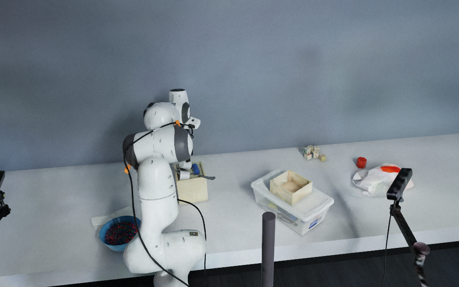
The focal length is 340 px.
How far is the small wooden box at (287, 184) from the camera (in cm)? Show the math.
True span ≈ 15.3 cm
Edge pixels: (276, 177), (305, 196)
Span in pixels = √((305 - 276)² + (196 - 177)²) = 35 px
Distance = focal length × true span / span in pixels = 340 × 15.3 / 35 = 148.6 cm
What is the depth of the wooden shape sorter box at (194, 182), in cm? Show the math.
True span ≈ 14.3 cm
Edge pixels: (176, 185), (206, 181)
Span in pixels = √((206 - 176)² + (185 - 181)²) = 30 px
Distance = focal length × true span / span in pixels = 340 × 14.3 / 30 = 162.1 cm
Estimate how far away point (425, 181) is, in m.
1.752
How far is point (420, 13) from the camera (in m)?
1.759
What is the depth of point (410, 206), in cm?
159.3
